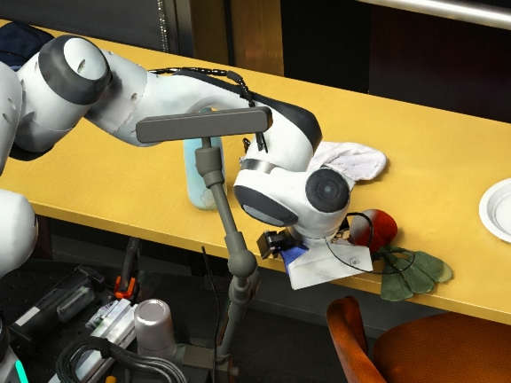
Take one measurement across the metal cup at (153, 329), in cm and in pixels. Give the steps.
Actual span ≈ 5.4 cm
Edge pixels: (135, 332), (172, 327)
Apparent span = √((172 − 135)² + (332 − 327)²) = 37 px
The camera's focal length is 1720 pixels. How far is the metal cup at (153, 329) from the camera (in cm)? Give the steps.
Distance = focal length × actual span ÷ apparent span = 1720 × 5.4 ÷ 37 = 251.0 cm
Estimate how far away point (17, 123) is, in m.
2.323
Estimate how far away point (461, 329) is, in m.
3.186
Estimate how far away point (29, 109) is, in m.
2.370
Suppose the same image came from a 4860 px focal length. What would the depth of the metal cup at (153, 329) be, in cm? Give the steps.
Distance = focal length × actual span ÷ apparent span = 4860 × 5.4 ÷ 37 = 709.3 cm
